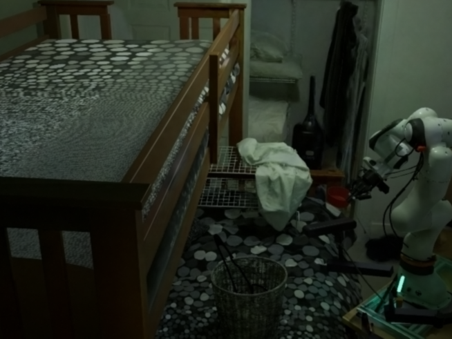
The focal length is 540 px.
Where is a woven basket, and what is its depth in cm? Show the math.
Position in the image: (224, 309)
Edge pixels: (214, 297), (283, 297)
Size in pixels = 283 - 214 = 69 px
True size ~ 24.2 cm
Depth = focal length * true size / size in pixels = 540 * 24.2 / 69 = 189.4 cm
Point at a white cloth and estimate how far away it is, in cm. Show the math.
Position in the image: (285, 195)
Edge pixels: (254, 187), (309, 169)
Size in pixels = sqrt((309 - 254)**2 + (187 - 169)**2) = 58 px
True size ~ 27.1 cm
Depth = focal length * true size / size in pixels = 540 * 27.1 / 58 = 252.3 cm
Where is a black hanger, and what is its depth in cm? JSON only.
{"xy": [215, 237], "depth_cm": 199.2}
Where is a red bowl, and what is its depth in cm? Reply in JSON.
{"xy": [339, 195], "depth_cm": 254.5}
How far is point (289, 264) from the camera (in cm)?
244.2
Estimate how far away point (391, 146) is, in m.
2.326
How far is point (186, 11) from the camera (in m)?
2.751
